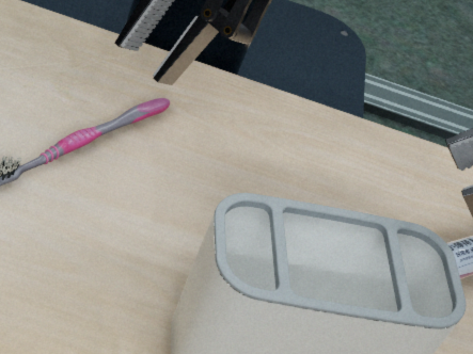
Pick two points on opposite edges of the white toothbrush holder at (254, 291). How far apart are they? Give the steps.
Actual size: about 15.7 cm
Edges: (183, 288), (449, 333)
Size in the image = sqrt((449 - 183)^2 + (333 - 288)^2) = 270 px
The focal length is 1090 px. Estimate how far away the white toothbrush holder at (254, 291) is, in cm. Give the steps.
Distance = focal length * actual size / size in the image = 1090 * 15.7 / 270 = 63.4 cm
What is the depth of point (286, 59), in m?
1.516
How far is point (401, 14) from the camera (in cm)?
217.6
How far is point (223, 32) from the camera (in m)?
0.750
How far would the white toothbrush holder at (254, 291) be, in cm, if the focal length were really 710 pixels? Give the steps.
Distance = focal length * actual size / size in the image = 710 * 15.7 / 270 = 41.3 cm
